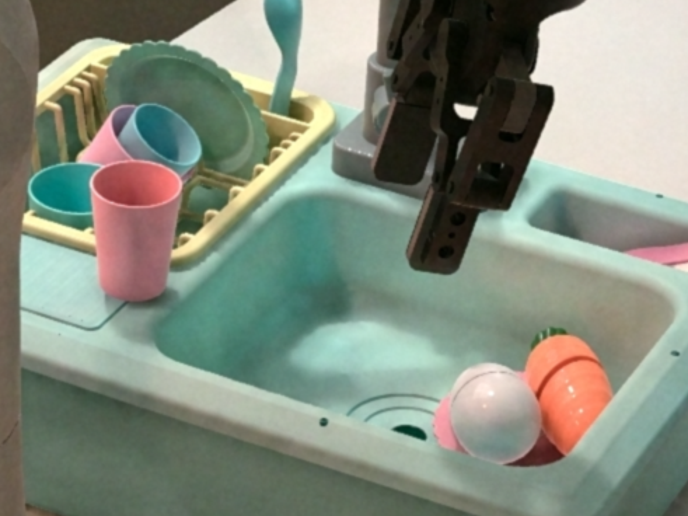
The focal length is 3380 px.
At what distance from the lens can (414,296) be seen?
162.9 cm

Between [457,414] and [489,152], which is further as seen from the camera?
[457,414]

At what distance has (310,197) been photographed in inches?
63.90

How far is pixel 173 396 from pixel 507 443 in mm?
154

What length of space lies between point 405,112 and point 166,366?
16.6 cm

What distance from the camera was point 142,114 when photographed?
163.7cm

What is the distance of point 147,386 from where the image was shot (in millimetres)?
1481

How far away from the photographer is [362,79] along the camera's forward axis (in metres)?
1.94

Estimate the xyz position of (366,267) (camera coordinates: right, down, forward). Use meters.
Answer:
(0.011, 0.004, 1.634)

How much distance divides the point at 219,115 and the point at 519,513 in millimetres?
333

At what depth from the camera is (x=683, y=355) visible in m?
1.51

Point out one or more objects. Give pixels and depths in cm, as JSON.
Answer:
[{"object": "pink cup", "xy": [140, 262], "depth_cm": 151.1}, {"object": "teal spoon", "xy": [286, 31], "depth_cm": 166.3}, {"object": "white toy egg", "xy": [498, 418], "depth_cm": 151.0}]

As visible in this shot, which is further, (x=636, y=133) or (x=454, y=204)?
(x=636, y=133)

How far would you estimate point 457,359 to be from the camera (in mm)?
1613

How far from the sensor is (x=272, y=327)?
1.62m

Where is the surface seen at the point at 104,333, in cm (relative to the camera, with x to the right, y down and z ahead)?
(-10.7, 3.3, 150.6)

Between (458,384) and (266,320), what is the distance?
126 mm

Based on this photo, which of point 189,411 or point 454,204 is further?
point 189,411
